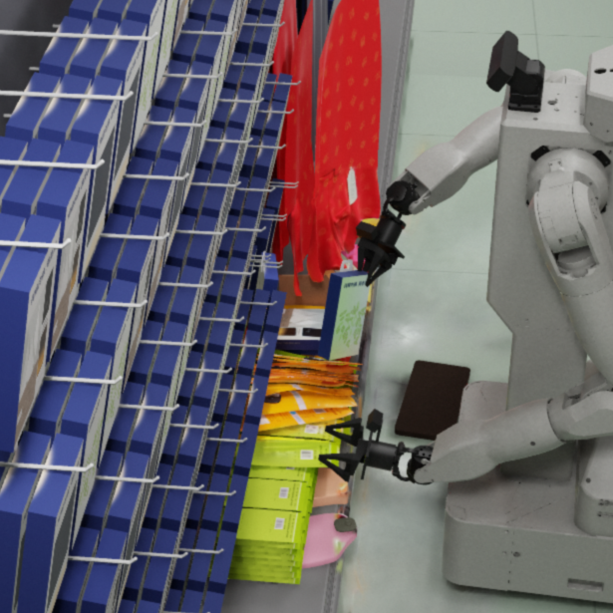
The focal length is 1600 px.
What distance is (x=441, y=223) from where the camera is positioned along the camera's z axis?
4.853 metres

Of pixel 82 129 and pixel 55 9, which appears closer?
pixel 82 129

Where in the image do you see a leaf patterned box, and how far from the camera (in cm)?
(346, 336), 360.4 cm

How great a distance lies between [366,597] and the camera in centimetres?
357.9

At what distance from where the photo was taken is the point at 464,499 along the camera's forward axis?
3472 millimetres

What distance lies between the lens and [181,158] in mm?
2270

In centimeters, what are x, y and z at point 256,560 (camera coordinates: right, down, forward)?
(-10.5, 53.4, 336.7)

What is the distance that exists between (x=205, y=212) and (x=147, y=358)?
414 mm

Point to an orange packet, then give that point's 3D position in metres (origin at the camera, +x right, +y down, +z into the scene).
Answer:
[348, 390], at (0.097, 0.194, 3.710)

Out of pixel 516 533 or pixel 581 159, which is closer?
pixel 581 159

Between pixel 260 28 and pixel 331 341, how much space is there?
0.740 m

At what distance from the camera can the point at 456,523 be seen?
342.9 centimetres

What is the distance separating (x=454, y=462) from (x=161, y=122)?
127.4cm

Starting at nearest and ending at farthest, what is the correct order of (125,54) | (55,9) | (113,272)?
(125,54), (113,272), (55,9)

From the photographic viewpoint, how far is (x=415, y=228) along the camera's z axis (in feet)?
15.846

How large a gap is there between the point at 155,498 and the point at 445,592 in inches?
50.37

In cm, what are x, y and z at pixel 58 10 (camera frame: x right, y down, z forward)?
(-40.1, -47.9, 258.6)

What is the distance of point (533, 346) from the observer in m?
3.316

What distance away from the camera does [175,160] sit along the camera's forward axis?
2.254 metres
